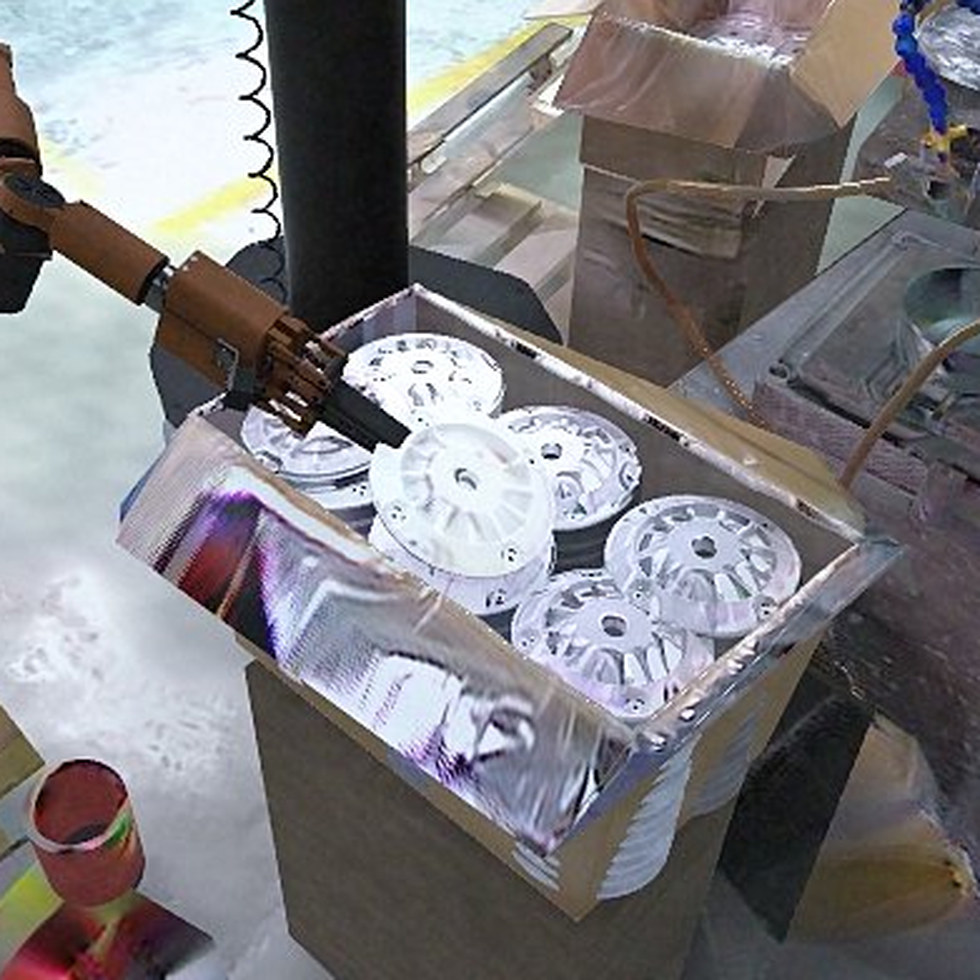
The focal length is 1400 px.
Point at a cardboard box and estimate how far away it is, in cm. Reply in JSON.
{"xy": [364, 906], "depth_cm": 147.1}
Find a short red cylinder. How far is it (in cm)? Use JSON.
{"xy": [96, 873], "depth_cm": 102.2}
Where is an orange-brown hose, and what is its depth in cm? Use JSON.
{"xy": [723, 191], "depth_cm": 114.6}
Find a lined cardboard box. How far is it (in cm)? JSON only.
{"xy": [580, 768], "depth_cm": 88.2}
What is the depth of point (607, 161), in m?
1.830
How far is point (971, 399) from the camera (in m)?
1.274
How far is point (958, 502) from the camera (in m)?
1.264
